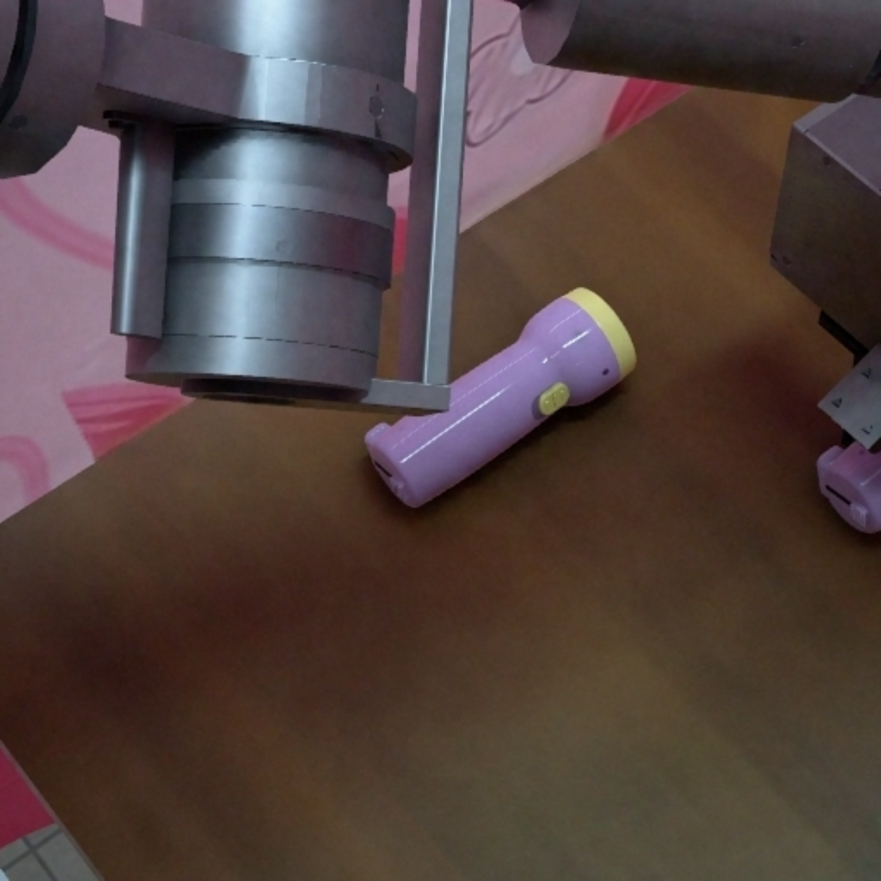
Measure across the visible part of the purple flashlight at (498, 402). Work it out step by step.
True size ~ 12.3 cm
Edges: (385, 482), (619, 318)
Size in the image = sqrt((619 - 385)**2 + (482 - 318)**2) = 286 px
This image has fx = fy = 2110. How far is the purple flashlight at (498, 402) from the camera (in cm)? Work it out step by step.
Distance = focal length * true size / size in the image = 2110 * 12.3 / 286 = 90.7 cm
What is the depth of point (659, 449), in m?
0.919
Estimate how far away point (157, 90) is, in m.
0.495
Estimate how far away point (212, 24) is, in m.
0.521
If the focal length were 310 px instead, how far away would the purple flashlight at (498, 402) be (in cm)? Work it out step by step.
Distance = focal length * true size / size in the image = 310 * 12.3 / 286 = 13.3 cm
